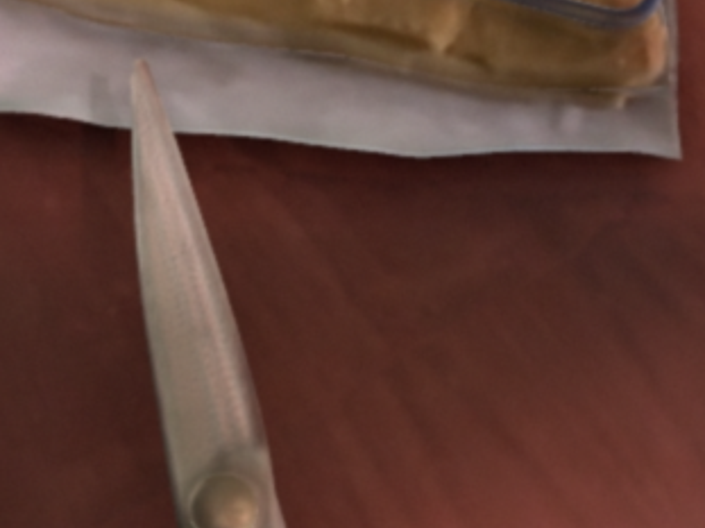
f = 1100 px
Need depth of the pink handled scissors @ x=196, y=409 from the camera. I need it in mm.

around 199 mm

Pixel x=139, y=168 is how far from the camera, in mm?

around 223 mm

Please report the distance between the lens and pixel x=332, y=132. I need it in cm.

around 29.2 cm

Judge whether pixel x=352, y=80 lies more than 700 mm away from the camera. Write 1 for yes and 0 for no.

0

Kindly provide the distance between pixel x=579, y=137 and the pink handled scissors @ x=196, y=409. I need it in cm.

around 15.1 cm

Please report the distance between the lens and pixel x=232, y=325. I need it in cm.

around 20.9 cm

